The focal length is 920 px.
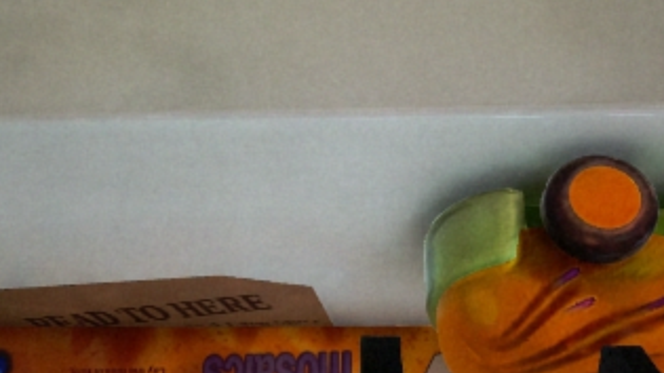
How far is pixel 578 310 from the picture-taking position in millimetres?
234

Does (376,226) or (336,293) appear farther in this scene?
(336,293)

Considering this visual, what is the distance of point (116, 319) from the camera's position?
36.2cm

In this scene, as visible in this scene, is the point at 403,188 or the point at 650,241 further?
the point at 403,188

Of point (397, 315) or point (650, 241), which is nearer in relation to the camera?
point (650, 241)

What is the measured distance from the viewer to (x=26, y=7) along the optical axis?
0.261 meters

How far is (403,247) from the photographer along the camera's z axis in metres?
0.300

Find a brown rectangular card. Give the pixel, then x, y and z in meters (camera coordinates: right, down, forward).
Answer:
(237, 298), at (-0.035, 0.041, 0.339)

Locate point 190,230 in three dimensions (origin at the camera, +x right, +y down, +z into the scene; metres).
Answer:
(-0.045, 0.014, 0.294)

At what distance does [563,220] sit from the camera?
234 millimetres

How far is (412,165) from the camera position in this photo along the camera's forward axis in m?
0.255

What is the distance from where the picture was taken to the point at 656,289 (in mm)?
237

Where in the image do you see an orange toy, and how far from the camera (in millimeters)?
[528,302], 237 millimeters

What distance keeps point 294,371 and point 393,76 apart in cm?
15.4

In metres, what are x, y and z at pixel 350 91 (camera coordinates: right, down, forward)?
(0.005, -0.024, 0.238)

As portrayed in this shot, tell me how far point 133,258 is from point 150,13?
0.307 ft

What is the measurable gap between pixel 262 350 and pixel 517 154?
0.153m

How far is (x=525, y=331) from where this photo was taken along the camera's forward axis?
9.29 inches

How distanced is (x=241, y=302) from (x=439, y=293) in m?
0.102
